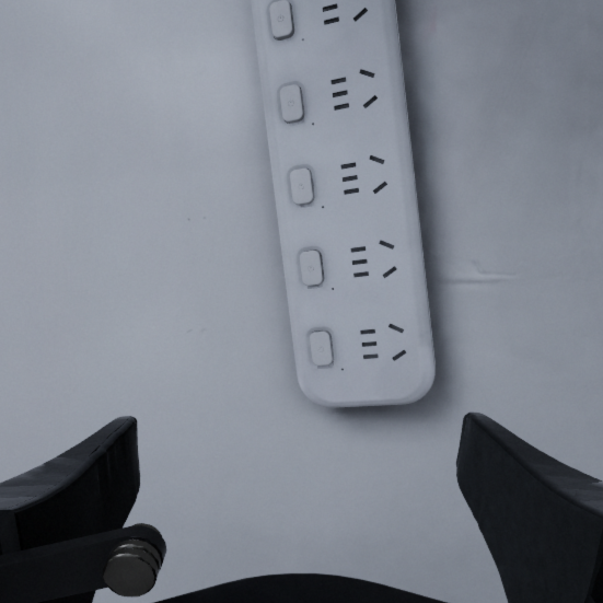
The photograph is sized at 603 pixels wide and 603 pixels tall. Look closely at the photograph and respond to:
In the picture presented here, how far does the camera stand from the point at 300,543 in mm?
310

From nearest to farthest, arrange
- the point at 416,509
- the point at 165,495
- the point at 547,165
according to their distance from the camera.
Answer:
1. the point at 547,165
2. the point at 416,509
3. the point at 165,495

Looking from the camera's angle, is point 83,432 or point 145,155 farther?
point 83,432

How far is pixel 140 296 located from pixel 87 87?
13.5 centimetres

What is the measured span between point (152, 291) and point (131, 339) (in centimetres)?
3.5

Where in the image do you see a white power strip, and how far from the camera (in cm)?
(343,93), 25.5 cm

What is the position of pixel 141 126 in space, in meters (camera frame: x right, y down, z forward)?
(-0.098, -0.107, 0.312)

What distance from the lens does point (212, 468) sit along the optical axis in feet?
1.051

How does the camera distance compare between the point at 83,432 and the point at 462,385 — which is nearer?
the point at 462,385

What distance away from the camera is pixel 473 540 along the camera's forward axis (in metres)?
0.284

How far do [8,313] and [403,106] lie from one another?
28.9cm

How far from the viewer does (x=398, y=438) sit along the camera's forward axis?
0.289 meters

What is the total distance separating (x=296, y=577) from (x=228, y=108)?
0.275m

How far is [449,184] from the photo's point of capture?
0.270 metres

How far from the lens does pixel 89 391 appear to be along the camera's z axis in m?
0.339

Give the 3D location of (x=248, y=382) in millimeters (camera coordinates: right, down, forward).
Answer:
(-31, 49, 309)

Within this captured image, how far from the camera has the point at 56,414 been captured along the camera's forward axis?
1.138 ft

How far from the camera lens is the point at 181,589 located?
1.095ft
